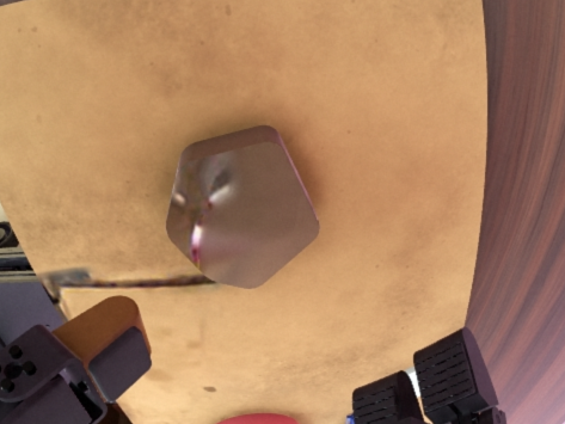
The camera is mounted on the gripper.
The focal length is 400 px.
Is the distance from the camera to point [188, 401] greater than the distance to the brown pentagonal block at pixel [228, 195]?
Yes.
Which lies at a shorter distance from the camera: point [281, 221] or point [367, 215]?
point [281, 221]
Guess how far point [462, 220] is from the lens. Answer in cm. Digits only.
20.7
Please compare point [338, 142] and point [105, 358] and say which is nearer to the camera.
point [105, 358]
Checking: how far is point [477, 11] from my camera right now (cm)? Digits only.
14.3
